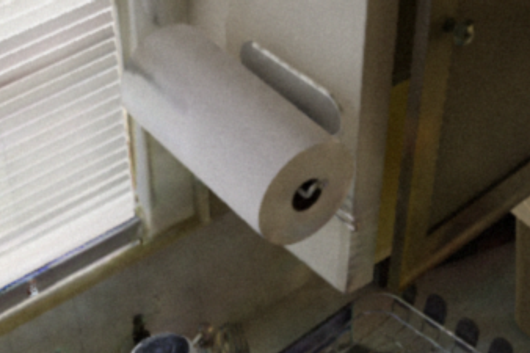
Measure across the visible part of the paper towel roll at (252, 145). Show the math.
Physical span ≈ 30.8 cm
Endpoints: (139, 45), (332, 216)
Apparent span = √((332 − 139)² + (216 − 45)²) = 258 px
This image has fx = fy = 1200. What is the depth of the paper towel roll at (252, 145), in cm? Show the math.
Distance from the camera = focal length × physical span ÷ apparent span = 1200 × 30.8 ÷ 258 = 143.3 cm
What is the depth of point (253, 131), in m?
1.297
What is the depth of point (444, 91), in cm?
134.4
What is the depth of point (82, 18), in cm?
143.7
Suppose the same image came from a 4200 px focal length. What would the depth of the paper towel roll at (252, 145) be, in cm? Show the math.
Distance from the camera = focal length × physical span ÷ apparent span = 4200 × 30.8 ÷ 258 = 501.4 cm
